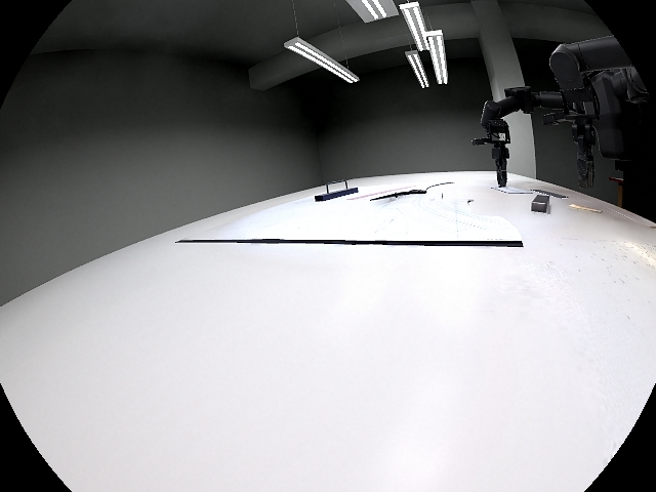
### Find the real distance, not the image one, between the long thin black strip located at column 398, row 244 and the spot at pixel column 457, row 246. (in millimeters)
90

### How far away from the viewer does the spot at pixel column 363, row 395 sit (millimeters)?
121

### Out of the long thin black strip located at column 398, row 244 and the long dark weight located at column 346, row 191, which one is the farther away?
long dark weight

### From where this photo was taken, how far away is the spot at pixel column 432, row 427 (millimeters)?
90

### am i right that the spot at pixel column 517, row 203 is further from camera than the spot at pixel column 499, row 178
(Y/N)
N.

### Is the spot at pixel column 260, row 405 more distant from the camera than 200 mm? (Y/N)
N.

